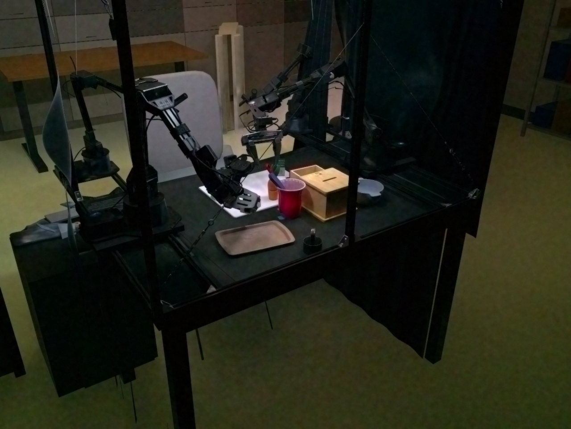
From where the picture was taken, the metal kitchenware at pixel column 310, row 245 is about 5.0 ft away.
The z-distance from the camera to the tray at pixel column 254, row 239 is 5.3 ft.
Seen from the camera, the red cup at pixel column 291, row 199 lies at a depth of 5.6 ft.
